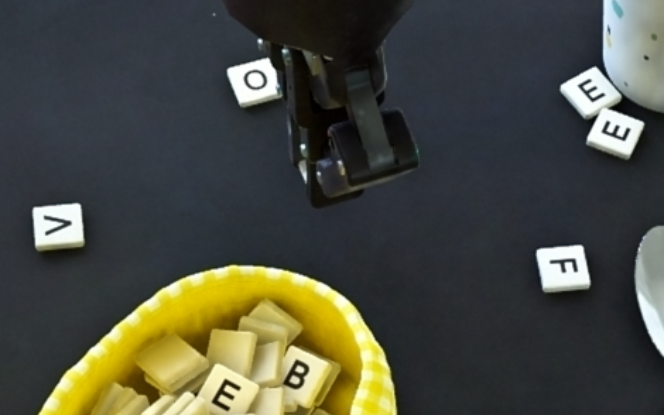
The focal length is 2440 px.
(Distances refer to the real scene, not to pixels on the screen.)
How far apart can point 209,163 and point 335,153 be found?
0.15 metres

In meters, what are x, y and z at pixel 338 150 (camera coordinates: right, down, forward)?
(0.002, -0.020, 0.855)

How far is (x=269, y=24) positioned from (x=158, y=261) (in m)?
0.18

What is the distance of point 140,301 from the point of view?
97.0 cm

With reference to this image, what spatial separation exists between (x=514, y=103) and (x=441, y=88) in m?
0.03

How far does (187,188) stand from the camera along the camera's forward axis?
100.1 cm

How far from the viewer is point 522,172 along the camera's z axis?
100.8cm

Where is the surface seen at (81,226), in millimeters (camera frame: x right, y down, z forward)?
(-100, 8, 984)

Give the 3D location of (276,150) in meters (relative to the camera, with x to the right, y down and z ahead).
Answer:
(-0.023, -0.024, 1.012)

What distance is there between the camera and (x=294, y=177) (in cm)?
100.5

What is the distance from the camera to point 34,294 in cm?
97.1

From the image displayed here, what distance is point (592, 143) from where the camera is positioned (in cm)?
101.3

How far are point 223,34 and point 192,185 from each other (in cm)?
7.9

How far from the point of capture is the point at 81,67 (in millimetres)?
1034

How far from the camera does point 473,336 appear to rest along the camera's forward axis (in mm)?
964

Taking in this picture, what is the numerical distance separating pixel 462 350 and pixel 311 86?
0.14 m

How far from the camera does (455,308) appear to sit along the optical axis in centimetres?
97.1
